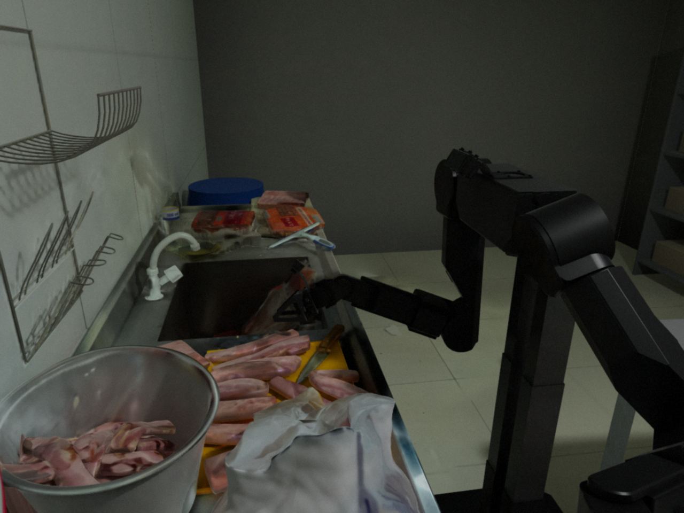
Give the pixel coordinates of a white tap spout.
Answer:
[194,242]

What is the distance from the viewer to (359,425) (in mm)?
684

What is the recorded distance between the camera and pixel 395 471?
2.363 feet

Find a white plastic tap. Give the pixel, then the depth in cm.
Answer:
[156, 287], 144.5 cm

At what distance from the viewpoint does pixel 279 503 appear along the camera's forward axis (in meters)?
0.655

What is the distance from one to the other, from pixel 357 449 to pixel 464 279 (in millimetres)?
631

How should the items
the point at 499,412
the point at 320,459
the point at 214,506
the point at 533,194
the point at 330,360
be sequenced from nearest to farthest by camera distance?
the point at 320,459, the point at 214,506, the point at 533,194, the point at 330,360, the point at 499,412

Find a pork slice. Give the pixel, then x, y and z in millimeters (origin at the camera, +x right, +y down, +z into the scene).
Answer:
[75,472], at (-348, 282, 651)

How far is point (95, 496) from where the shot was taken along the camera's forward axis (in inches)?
23.54

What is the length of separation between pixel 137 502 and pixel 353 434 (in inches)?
11.29

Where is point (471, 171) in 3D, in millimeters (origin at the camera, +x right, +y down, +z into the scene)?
(232, -152, 894)

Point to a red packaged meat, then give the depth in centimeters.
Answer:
(222, 224), 192.0 centimeters

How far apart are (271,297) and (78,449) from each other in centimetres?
105.3

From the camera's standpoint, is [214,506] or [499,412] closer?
[214,506]

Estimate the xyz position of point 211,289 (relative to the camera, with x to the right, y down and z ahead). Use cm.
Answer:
(-46.7, 11.7, 178.3)

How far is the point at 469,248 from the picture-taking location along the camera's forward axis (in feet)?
3.835

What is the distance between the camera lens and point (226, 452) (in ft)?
2.717

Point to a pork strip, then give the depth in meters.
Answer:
(326, 385), 1.001 meters

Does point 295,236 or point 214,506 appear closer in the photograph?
point 214,506

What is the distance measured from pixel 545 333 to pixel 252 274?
106.9cm

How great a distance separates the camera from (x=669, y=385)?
673mm

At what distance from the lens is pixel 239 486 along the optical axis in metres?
0.674
